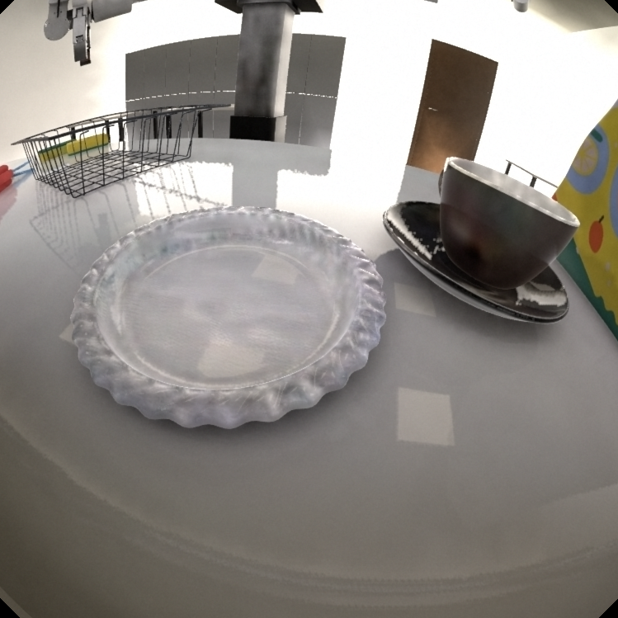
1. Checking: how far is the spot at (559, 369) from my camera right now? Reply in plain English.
Somewhere near 13.4 cm.
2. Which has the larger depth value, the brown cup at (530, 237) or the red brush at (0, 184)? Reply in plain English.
That would be the red brush.
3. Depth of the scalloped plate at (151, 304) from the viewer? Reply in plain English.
Around 13.2 cm.
